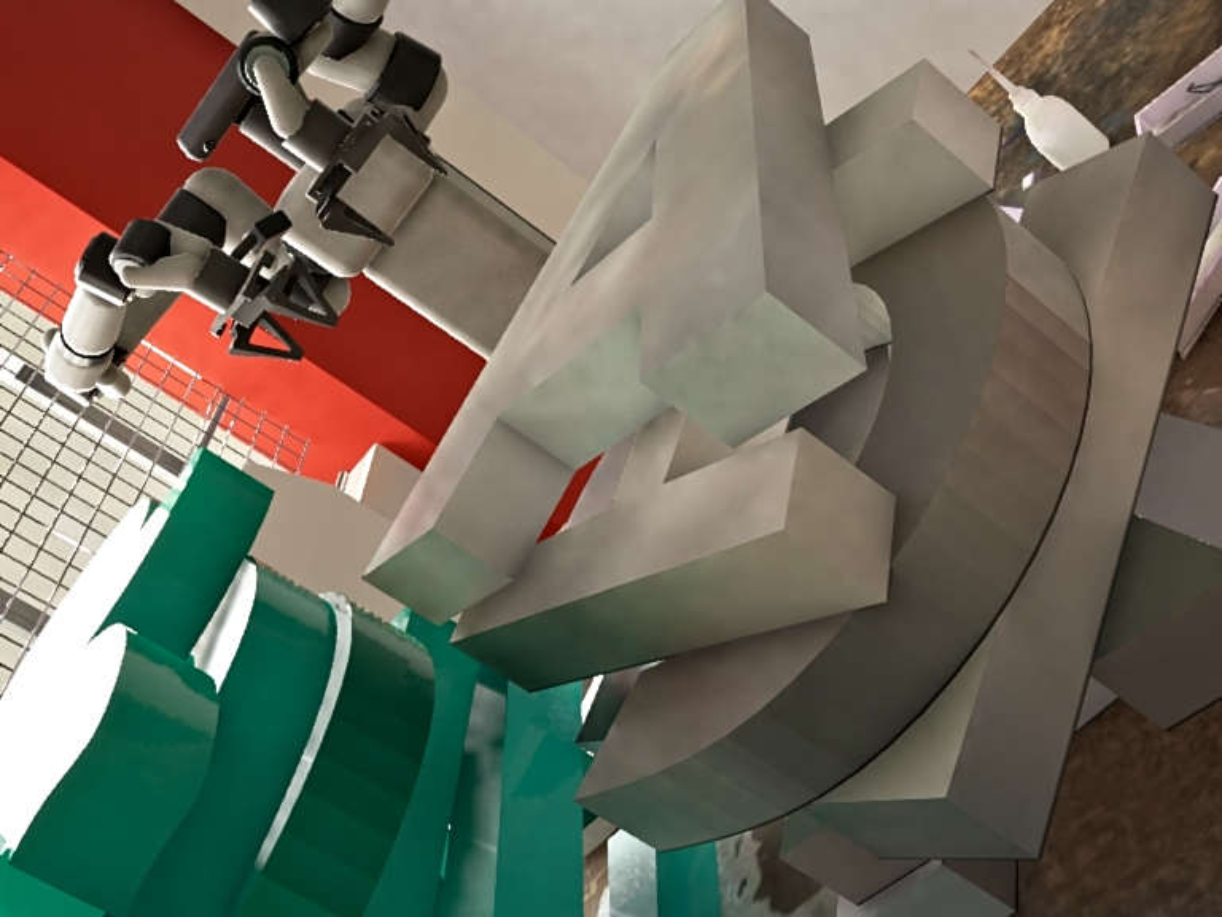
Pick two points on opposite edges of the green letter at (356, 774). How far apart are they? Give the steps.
Physical span ~ 5.5 cm
Edge pixels: (301, 759), (413, 791)
Apparent span = sqrt((413 - 301)**2 + (791 - 759)**2) = 116 px
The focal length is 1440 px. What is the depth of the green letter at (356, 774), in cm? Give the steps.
Depth = focal length * physical span / apparent span = 1440 * 5.5 / 116 = 68.3 cm
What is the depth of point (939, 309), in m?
0.62
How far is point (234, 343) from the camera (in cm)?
156.4
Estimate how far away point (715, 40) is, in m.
0.79
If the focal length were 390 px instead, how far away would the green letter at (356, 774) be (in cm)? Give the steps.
Depth = focal length * physical span / apparent span = 390 * 5.5 / 116 = 18.5 cm
